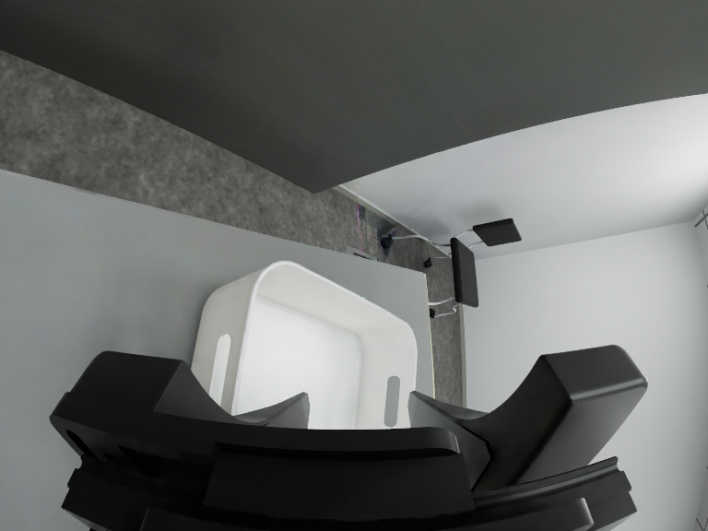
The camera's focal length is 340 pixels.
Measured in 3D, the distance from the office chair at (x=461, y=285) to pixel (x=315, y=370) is 1.751 metres.
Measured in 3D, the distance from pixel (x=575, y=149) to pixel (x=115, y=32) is 1.950 metres.
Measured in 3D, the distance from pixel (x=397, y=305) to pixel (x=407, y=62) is 0.714 metres.
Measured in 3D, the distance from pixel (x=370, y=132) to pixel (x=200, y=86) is 0.639 metres.
